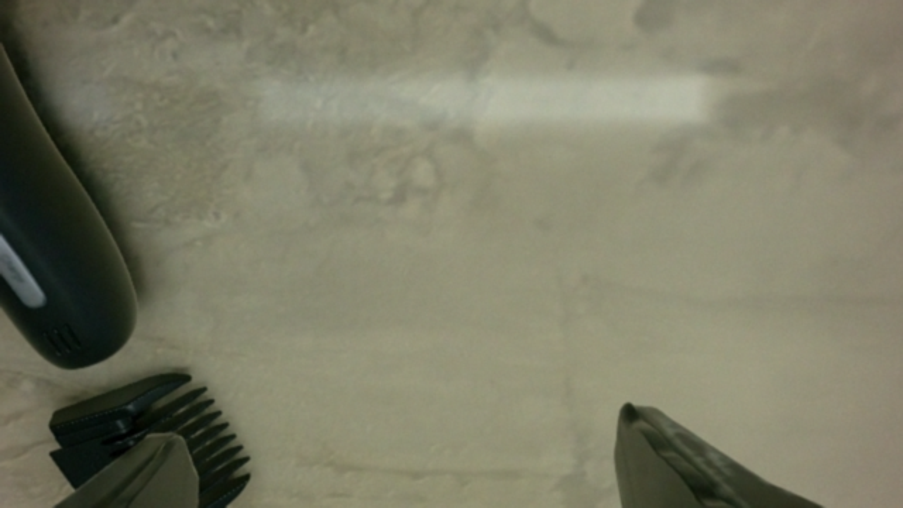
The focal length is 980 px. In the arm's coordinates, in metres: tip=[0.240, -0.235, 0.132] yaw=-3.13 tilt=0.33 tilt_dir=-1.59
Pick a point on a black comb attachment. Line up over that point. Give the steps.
Black comb attachment: pixel (98, 429)
Spot straight below the gripper: (388, 105)
Gap right in the picture ≈ -0.092 m
Gap up in the picture ≈ -0.091 m
Picture right, in the arm's axes = (cos(yaw), sin(yaw)) = (cos(-3.13), sin(-3.13)) = (-1.000, -0.012)
Picture up, in the arm's axes = (-sin(yaw), cos(yaw)) = (0.012, -1.000)
Move = gap right · picture right + gap up · picture up = -0.092 · (-1.000, -0.012) + (-0.091) · (0.012, -1.000) = (0.091, 0.092) m
Target = tip + move = (0.240, -0.235) + (0.091, 0.092) = (0.331, -0.143) m
Distance to move = √(0.091² + 0.092²) = 0.129 m
Lined up before the move (within 0.02 m)? 0.129 ≥ 0.02, so no
